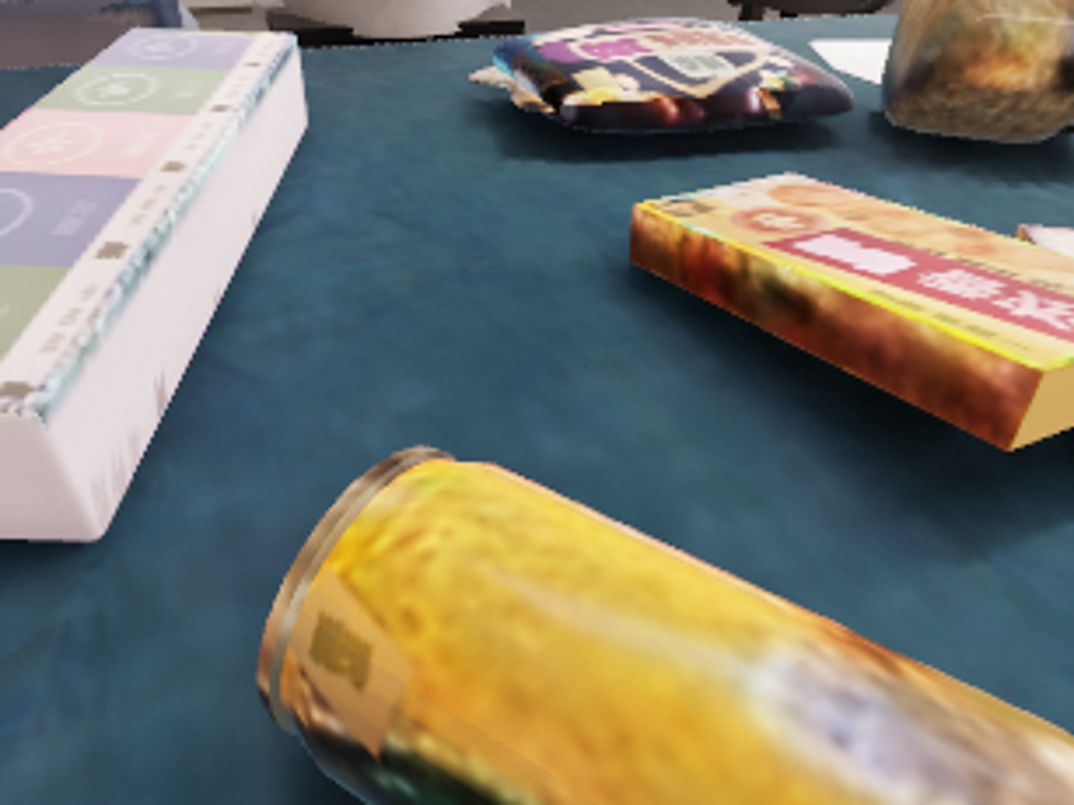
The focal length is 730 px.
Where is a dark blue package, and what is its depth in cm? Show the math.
Position in the image: (701, 68)
Edges: (469, 75), (832, 75)
Size in the image = 832 - 469 = 363 px
Real size ≈ 18.8 cm
Distance = focal length × real size / size in the image = 730 × 18.8 / 363 = 37.8 cm
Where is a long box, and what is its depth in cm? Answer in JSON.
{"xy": [124, 197], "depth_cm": 21.8}
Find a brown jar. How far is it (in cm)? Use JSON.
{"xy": [1026, 68], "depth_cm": 34.4}
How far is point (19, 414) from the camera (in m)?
0.148
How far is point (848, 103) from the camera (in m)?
0.375
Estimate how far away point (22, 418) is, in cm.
14.9
